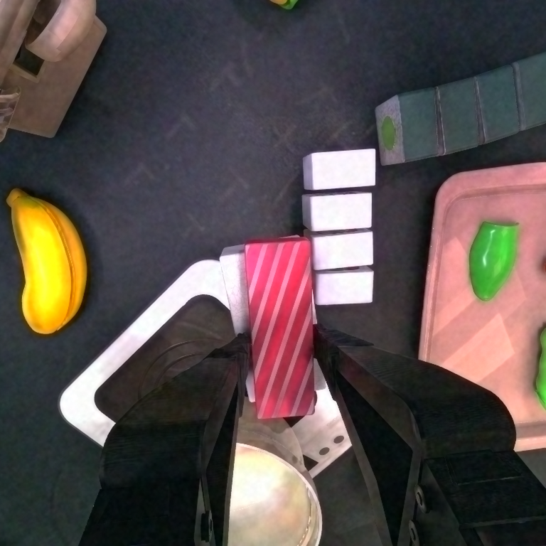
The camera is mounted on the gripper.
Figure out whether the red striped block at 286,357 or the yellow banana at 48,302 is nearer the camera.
The red striped block

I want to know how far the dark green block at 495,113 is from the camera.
Roughly 19.2 centimetres

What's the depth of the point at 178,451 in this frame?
Roughly 6.7 centimetres

